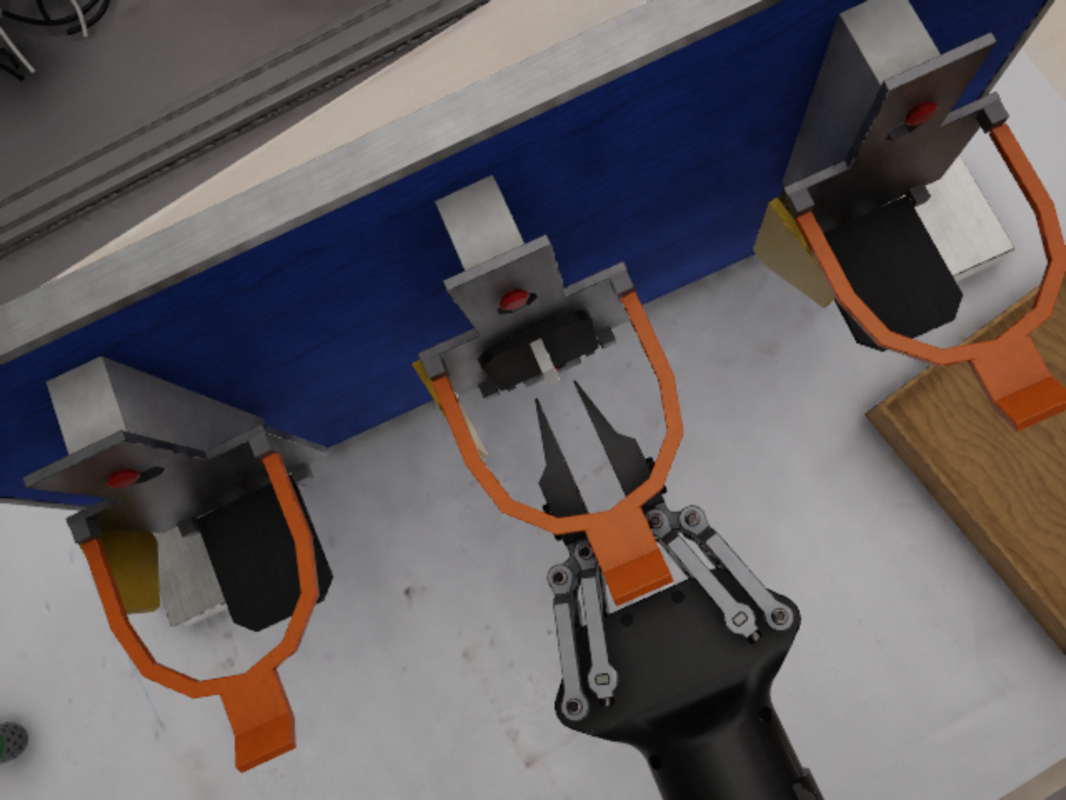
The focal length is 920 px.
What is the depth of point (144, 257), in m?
0.289
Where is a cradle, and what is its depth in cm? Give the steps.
Position in the image: (120, 549)
Edge pixels: (116, 637), (311, 522)
Size in pixels = sqrt((311 - 116)**2 + (637 - 522)**2) = 226 px
Physical size ~ 8.5 cm
Depth = focal length * physical size / size in pixels = 920 * 8.5 / 226 = 34.6 cm
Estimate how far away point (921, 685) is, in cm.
50.4
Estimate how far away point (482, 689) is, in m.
0.532
